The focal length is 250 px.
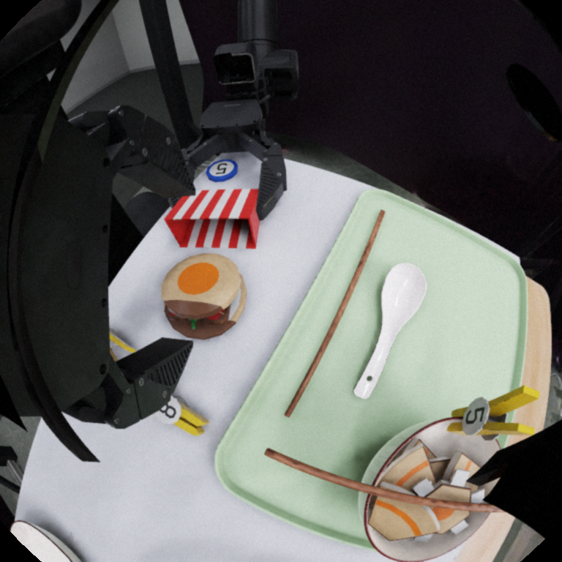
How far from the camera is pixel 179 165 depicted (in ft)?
0.471

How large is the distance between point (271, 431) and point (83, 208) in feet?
0.664

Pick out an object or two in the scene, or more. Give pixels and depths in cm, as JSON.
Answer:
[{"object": "bun", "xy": [193, 298], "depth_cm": 21.1}, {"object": "red-and-white striped container", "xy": [215, 228], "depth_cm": 28.9}, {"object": "peg", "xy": [190, 418], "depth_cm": 17.9}, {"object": "white ceramic soup spoon", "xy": [403, 301], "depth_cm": 23.2}, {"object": "brown wooden chopstick", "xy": [334, 325], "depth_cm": 22.3}]

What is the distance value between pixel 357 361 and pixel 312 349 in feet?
0.138

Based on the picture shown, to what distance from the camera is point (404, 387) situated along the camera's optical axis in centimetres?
19.7

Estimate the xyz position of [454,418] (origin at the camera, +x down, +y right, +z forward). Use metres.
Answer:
(0.092, 0.117, 0.125)

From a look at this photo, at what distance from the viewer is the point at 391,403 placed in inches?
7.56

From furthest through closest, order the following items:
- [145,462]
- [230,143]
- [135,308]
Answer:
[230,143]
[135,308]
[145,462]

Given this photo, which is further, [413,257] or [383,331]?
[413,257]

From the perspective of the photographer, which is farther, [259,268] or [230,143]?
[230,143]

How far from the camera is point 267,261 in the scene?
0.267 metres

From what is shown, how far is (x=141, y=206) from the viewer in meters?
0.748

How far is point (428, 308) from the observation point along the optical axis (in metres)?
0.231

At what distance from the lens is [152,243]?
28.6 cm

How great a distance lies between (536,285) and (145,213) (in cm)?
99.7

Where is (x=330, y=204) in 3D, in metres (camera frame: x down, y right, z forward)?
(-0.095, 0.061, 0.302)

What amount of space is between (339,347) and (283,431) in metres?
0.089

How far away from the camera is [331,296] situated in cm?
24.2
